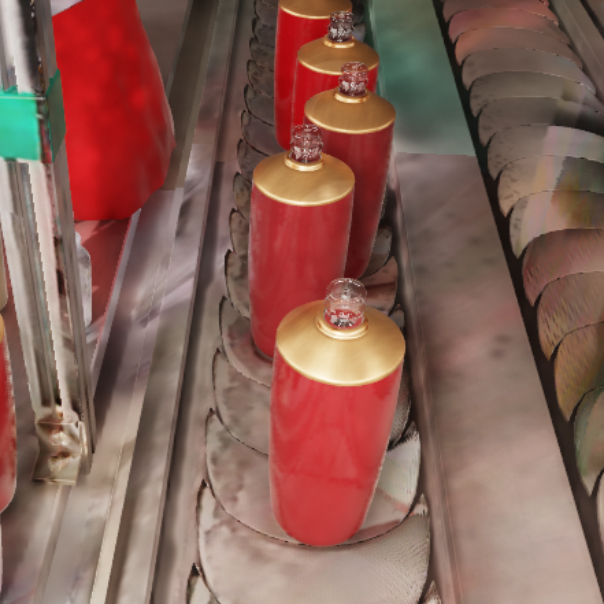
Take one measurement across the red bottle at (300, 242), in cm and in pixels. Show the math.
Actual span ≈ 7.8 cm
Edges: (249, 238), (347, 246)
Apparent span = sqrt((347 - 249)^2 + (246 - 238)^2) = 98 px
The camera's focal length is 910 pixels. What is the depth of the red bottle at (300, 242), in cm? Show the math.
Distance = focal length * actual span / apparent span = 910 * 7.8 / 98 = 72.4 cm
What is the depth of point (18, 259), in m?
0.62
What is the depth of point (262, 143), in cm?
108.9
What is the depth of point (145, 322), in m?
0.92
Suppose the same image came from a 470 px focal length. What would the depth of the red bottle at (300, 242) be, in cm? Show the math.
Distance = focal length * actual span / apparent span = 470 * 7.8 / 98 = 37.4 cm
